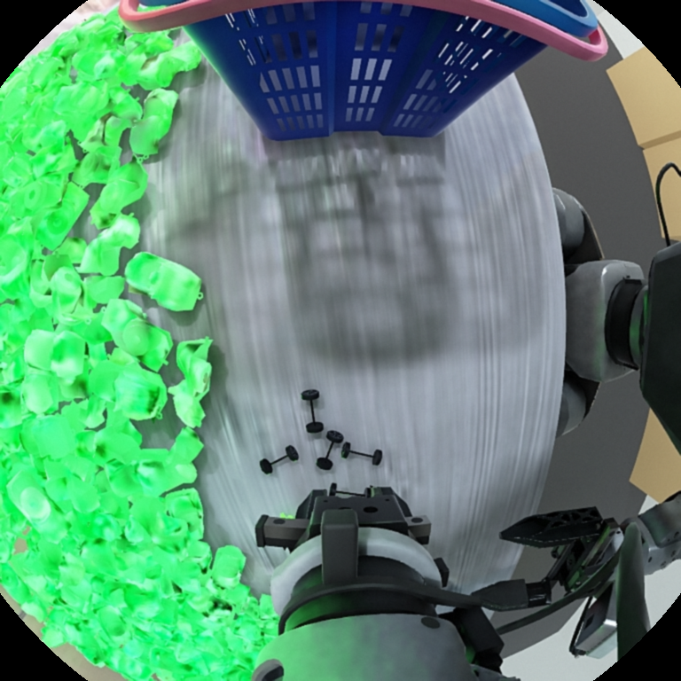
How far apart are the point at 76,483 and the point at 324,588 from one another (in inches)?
7.62

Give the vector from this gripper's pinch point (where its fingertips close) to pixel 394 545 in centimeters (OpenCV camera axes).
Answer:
(1.1, -4.1, -11.1)

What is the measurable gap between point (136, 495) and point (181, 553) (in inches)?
2.60

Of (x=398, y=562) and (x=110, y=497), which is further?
(x=110, y=497)

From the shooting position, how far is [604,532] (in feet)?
0.353

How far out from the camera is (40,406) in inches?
4.69

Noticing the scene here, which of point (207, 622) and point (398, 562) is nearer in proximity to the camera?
point (398, 562)

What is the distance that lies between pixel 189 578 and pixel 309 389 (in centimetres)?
20.5

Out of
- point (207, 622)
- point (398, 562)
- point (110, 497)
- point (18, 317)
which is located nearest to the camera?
point (398, 562)

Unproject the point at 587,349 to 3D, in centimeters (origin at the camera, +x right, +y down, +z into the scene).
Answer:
(25.9, 1.0, 23.0)

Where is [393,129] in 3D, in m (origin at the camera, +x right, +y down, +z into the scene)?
(0.035, -0.141, 0.158)

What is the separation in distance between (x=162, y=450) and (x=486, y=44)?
1.016 feet

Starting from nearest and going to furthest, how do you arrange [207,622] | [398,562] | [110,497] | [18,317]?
1. [398,562]
2. [18,317]
3. [110,497]
4. [207,622]

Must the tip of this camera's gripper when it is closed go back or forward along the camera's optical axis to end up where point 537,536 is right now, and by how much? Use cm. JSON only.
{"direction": "back", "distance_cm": 6.1}

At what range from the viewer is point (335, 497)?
0.114 m

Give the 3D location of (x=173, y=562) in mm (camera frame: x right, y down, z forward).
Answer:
(-140, 186, 166)

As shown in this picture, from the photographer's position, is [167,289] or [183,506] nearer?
[167,289]

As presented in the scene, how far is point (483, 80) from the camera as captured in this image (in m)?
0.089

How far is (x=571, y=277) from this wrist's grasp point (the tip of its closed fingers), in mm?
303

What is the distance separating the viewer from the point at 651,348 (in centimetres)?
13.7

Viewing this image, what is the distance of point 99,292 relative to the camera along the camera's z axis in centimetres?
15.0

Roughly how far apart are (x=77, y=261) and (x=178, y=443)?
6.46 inches

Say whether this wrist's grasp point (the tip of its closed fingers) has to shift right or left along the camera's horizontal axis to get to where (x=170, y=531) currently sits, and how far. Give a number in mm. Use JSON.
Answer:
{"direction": "left", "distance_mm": 141}

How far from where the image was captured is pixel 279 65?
0.083 meters

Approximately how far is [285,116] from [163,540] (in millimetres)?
292

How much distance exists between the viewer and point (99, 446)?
0.138 metres

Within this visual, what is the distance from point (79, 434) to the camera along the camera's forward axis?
0.145 m
